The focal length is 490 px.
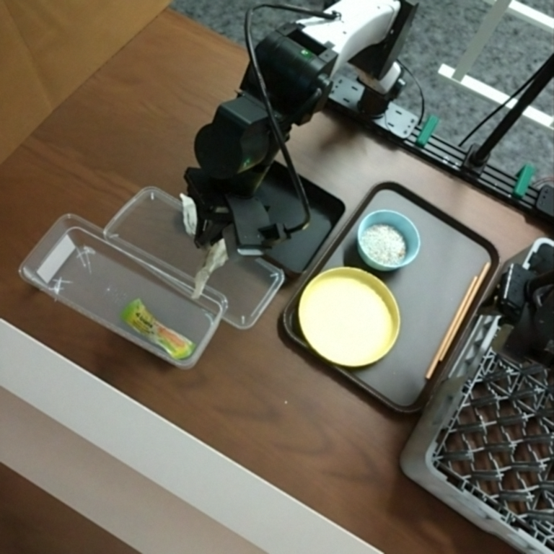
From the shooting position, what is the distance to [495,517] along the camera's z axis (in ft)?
2.359

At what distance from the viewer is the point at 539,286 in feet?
2.181

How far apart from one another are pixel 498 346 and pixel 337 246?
1.236 feet

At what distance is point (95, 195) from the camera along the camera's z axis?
0.949 meters

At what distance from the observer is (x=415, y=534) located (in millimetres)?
792

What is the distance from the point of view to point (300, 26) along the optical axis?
1.725 ft

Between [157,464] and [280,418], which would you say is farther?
[280,418]

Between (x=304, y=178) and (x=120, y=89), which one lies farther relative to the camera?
(x=120, y=89)

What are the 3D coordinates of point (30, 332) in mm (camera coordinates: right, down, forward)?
(-422, 95, 841)

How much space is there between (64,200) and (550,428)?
3.250ft

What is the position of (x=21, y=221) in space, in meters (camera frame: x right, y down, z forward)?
(-0.475, -0.103, 0.913)

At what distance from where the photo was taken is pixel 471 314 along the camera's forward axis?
3.050ft

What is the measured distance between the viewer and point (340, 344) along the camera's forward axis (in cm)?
88.7

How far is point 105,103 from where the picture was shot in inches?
40.57

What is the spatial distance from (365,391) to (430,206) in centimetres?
40.7

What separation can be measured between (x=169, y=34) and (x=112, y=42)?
137mm
